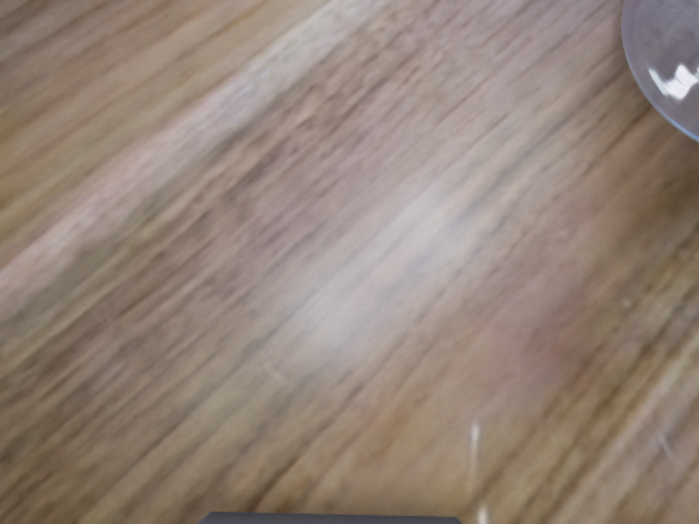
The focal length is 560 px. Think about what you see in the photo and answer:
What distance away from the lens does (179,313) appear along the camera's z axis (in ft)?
0.429

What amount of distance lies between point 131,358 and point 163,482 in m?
0.028

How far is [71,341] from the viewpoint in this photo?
12.9 cm

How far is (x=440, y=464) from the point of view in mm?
124

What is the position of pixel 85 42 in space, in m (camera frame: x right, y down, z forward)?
(-0.070, -0.058, 0.148)

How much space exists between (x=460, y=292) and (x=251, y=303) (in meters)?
0.049

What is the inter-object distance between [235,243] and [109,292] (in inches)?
1.23

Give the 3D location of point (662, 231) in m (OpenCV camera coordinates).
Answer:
(0.077, -0.008, 0.138)

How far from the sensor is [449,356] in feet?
0.425

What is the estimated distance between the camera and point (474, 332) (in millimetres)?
131

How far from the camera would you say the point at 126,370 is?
127 millimetres

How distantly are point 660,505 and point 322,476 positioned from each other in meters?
0.074

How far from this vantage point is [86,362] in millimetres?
128

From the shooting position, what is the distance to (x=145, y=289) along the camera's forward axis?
0.132 metres

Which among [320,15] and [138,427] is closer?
[138,427]

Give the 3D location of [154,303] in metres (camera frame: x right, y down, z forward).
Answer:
(-0.045, 0.010, 0.131)

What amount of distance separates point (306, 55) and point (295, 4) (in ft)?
0.052

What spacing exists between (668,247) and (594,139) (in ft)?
0.106

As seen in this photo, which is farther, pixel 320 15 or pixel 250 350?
pixel 320 15

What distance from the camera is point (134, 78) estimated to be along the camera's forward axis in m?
0.146
